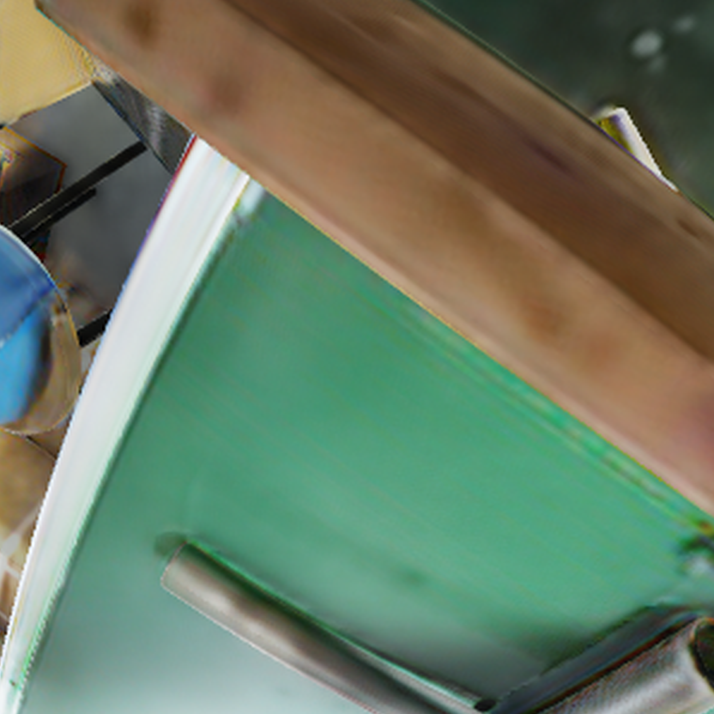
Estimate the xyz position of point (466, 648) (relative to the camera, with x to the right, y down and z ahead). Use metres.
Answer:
(0.036, 0.105, 0.246)

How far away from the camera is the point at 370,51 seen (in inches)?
3.61

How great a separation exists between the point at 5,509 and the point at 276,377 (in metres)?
0.775

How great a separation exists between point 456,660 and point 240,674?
105 mm

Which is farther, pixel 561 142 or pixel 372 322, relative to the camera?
pixel 372 322

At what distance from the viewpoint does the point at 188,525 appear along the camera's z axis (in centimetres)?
25.7

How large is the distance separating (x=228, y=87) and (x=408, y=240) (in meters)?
0.028

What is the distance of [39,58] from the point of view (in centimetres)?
42.6

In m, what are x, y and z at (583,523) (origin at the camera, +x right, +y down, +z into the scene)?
(0.065, 0.050, 0.203)

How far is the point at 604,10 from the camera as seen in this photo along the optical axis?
5.31 inches

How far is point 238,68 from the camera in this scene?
7.9 centimetres

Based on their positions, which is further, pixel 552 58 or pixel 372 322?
pixel 372 322

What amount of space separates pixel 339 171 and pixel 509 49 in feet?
0.284

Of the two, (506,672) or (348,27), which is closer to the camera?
(348,27)

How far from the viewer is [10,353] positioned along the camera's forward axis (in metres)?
0.706

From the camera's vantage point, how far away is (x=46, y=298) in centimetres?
67.1

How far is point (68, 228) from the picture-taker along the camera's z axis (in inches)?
44.21

